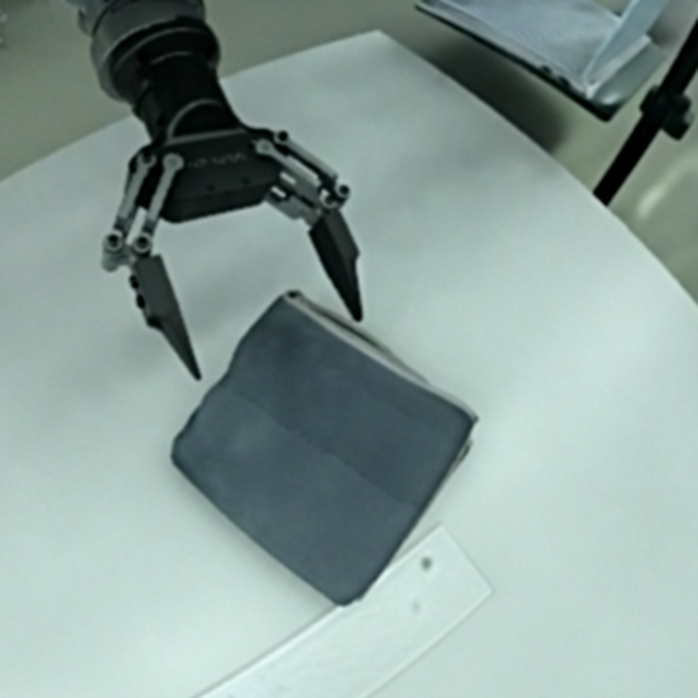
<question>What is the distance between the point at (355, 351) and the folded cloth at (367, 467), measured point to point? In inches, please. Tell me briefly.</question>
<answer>3.6 in</answer>
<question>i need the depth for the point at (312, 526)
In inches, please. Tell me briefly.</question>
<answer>Looks like 12.8 in.</answer>
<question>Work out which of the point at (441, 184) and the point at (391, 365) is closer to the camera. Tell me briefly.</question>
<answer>Looks like the point at (391, 365).</answer>
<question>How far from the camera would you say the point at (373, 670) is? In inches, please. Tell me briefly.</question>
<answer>About 12.9 in.</answer>
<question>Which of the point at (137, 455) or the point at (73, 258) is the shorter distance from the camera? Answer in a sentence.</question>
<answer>The nearer one is the point at (137, 455).</answer>
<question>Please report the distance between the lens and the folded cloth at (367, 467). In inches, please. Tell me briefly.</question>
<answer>Somewhere near 13.5 in.</answer>
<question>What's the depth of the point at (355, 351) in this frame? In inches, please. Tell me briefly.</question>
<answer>Somewhere near 15.3 in.</answer>
